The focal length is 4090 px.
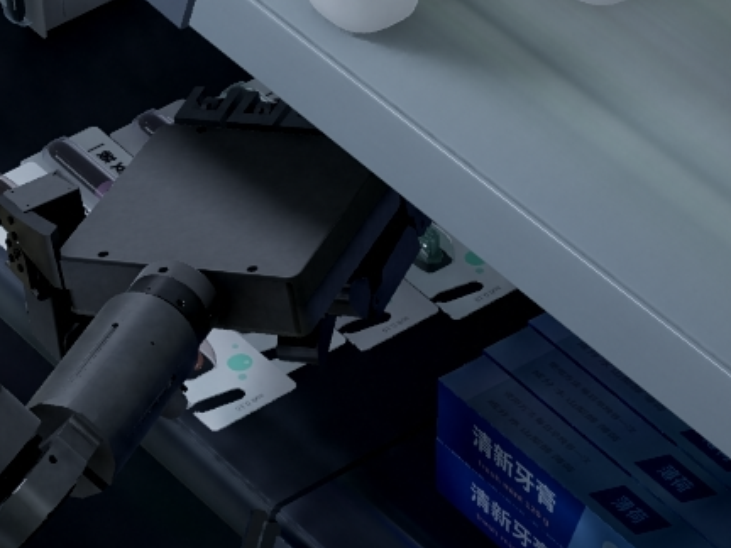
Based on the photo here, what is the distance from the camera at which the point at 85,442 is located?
1775mm

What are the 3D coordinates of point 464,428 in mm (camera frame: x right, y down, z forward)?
(49, 77, 2024)

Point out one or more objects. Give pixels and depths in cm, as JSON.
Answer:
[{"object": "toothbrush pack", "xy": [408, 310], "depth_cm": 218.1}]

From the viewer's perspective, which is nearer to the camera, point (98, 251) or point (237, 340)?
point (98, 251)

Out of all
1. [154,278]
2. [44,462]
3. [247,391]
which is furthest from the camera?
[247,391]

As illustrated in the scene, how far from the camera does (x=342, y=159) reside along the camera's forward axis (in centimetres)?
193.3

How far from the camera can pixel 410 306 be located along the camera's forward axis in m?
2.183

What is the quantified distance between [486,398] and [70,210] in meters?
0.235

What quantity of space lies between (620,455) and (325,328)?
17.0 cm

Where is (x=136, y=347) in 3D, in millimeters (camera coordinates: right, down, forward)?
(-102, 33, 1815)

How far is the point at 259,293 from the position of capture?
1.864 meters

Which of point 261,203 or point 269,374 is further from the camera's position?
point 269,374

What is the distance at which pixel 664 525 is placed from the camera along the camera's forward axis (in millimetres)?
1940

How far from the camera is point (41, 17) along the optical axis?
236.7 centimetres

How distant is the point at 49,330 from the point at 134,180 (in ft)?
0.277

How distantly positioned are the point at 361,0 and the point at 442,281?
1.450 ft

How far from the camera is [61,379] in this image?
1794 millimetres

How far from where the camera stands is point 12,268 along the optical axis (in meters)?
1.951
